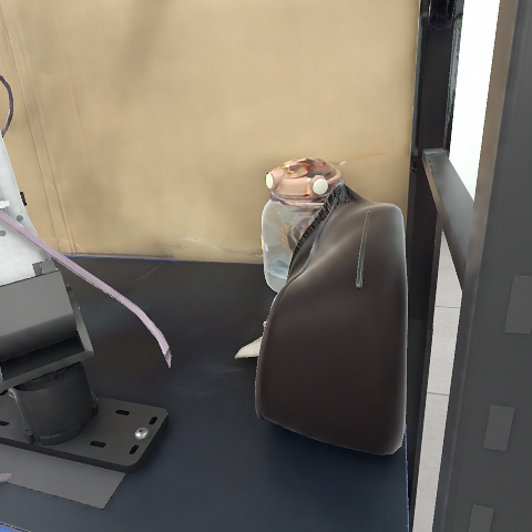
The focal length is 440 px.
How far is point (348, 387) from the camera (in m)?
0.303
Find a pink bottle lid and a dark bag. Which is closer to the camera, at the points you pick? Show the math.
Pink bottle lid: at (296, 184), depth ≈ 55.0 cm
Dark bag: at (331, 351), depth ≈ 30.3 cm
Depths: 30.3 < 55.0
Answer: dark bag
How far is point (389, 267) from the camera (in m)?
0.307
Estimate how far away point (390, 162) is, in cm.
62.5
